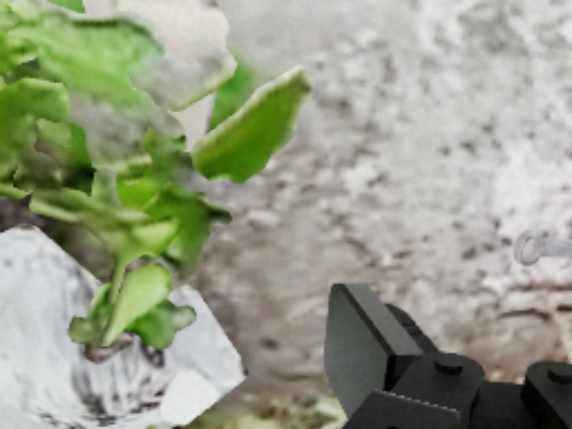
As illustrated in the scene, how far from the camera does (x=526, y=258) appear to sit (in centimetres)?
32.0

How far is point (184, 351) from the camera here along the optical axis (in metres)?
0.284

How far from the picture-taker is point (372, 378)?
4.88 inches

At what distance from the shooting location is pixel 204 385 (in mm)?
292

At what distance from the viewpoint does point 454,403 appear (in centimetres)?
10.0

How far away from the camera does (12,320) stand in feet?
0.872

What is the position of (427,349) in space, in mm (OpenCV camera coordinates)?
(27, 25, 128)

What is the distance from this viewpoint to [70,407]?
0.854 ft

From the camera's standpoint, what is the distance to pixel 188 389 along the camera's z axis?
290mm

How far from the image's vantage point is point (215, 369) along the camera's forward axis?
11.39 inches
